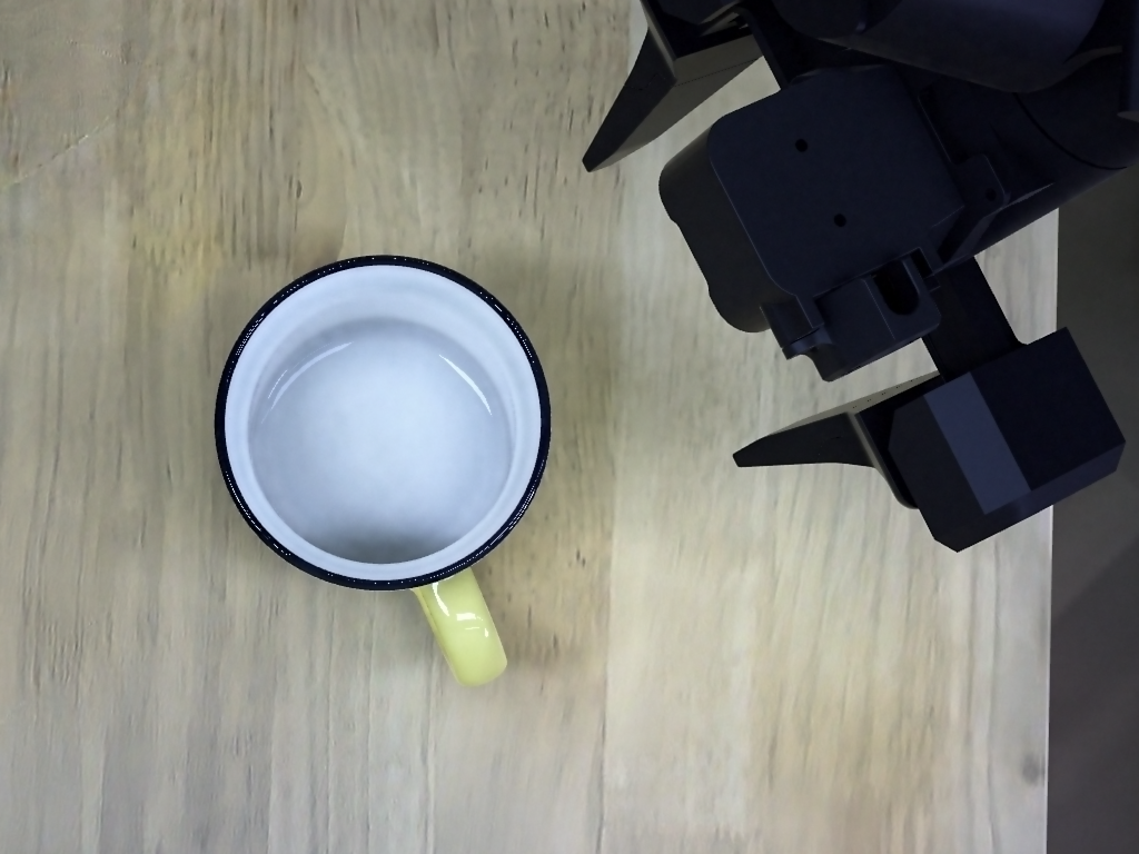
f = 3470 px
1. To pick up the yellow mug, how wide is it across, in mm?
93 mm.
